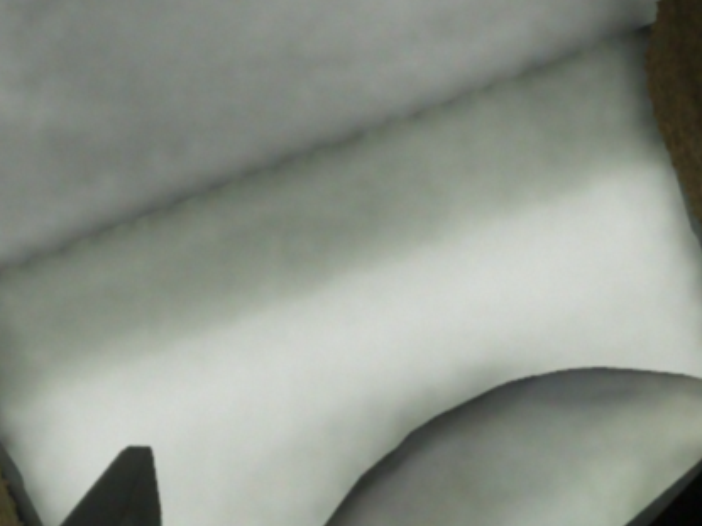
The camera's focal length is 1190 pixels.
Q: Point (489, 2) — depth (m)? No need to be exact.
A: Somewhere near 0.35 m.
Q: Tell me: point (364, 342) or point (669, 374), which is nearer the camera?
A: point (669, 374)
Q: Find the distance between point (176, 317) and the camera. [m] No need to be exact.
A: Roughly 0.37 m.
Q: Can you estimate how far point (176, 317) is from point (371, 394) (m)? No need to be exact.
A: I'd say 0.07 m.
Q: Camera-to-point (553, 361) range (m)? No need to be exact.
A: Maybe 0.34 m.
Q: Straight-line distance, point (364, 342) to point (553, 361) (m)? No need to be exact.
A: Best guess: 0.06 m.
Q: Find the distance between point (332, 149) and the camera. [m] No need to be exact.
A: Depth: 0.39 m.
